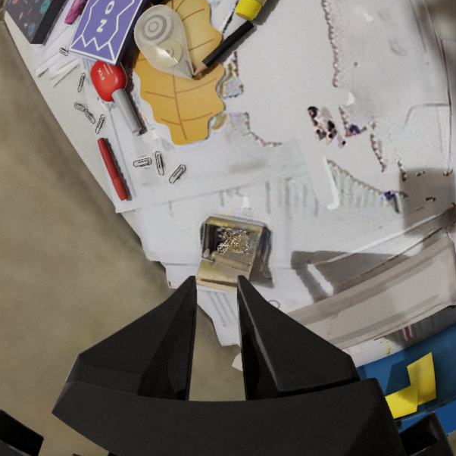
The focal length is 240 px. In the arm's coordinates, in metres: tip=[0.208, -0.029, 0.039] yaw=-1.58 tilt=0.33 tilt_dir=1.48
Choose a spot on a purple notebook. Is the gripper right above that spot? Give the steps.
Purple notebook: pixel (96, 25)
Going straight down, the gripper lands at: (253, 215)
Gap right in the picture ≈ -0.149 m
Gap up in the picture ≈ 0.189 m
Picture right, in the arm's axes = (cos(yaw), sin(yaw)) = (cos(-1.58), sin(-1.58)) = (-0.009, -1.000)
Picture up, in the arm's axes = (-sin(yaw), cos(yaw)) = (1.000, -0.009)
Move = gap right × picture right + gap up × picture up = -0.149 × (-0.009, -1.000) + 0.189 × (1.000, -0.009) = (0.190, 0.147) m
Goal = tip + move = (0.208, -0.029) + (0.190, 0.147) = (0.398, 0.118) m
Length of the move = √(0.190² + 0.147²) = 0.240 m
Lined up (within 0.02 m)? 0.240 ≥ 0.02, so no
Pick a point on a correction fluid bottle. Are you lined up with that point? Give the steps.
Correction fluid bottle: pixel (104, 74)
Going straight down, the gripper lands at: (253, 215)
Gap right in the picture ≈ -0.136 m
Gap up in the picture ≈ 0.132 m
Picture right, in the arm's axes = (cos(yaw), sin(yaw)) = (cos(-1.58), sin(-1.58)) = (-0.009, -1.000)
Picture up, in the arm's axes = (-sin(yaw), cos(yaw)) = (1.000, -0.009)
Move = gap right × picture right + gap up × picture up = -0.136 × (-0.009, -1.000) + 0.132 × (1.000, -0.009) = (0.133, 0.135) m
Goal = tip + move = (0.208, -0.029) + (0.133, 0.135) = (0.341, 0.106) m
Length of the move = √(0.133² + 0.135²) = 0.190 m
Lined up (within 0.02 m)? 0.190 ≥ 0.02, so no
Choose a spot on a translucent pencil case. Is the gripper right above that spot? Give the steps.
Translucent pencil case: pixel (373, 315)
Going straight down, the gripper lands at: (253, 215)
Gap right in the picture ≈ 0.125 m
Gap up in the picture ≈ -0.078 m
Picture right, in the arm's axes = (cos(yaw), sin(yaw)) = (cos(-1.58), sin(-1.58)) = (-0.009, -1.000)
Picture up, in the arm's axes = (-sin(yaw), cos(yaw)) = (1.000, -0.009)
Move = gap right × picture right + gap up × picture up = 0.125 × (-0.009, -1.000) + (-0.078) × (1.000, -0.009) = (-0.079, -0.124) m
Goal = tip + move = (0.208, -0.029) + (-0.079, -0.124) = (0.129, -0.153) m
Length of the move = √((-0.079)² + (-0.124)²) = 0.147 m
Lined up (within 0.02 m)? 0.147 ≥ 0.02, so no
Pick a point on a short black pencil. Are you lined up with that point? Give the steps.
Short black pencil: pixel (241, 33)
Going straight down, the gripper lands at: (253, 215)
Gap right in the picture ≈ -0.008 m
Gap up in the picture ≈ 0.146 m
Picture right, in the arm's axes = (cos(yaw), sin(yaw)) = (cos(-1.58), sin(-1.58)) = (-0.009, -1.000)
Picture up, in the arm's axes = (-sin(yaw), cos(yaw)) = (1.000, -0.009)
Move = gap right × picture right + gap up × picture up = -0.008 × (-0.009, -1.000) + 0.146 × (1.000, -0.009) = (0.146, 0.007) m
Goal = tip + move = (0.208, -0.029) + (0.146, 0.007) = (0.354, -0.022) m
Length of the move = √(0.146² + 0.007²) = 0.146 m
Lined up (within 0.02 m)? 0.146 ≥ 0.02, so no
